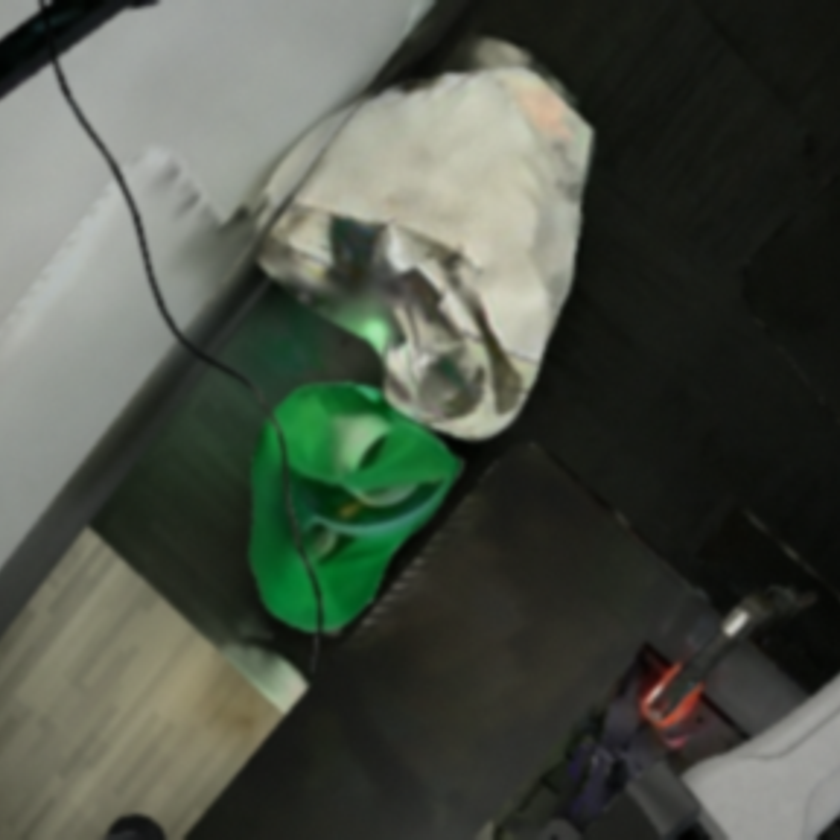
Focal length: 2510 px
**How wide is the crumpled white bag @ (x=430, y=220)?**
Around 0.30 metres, I'd say.

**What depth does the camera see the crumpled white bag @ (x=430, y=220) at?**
2.58 metres from the camera.

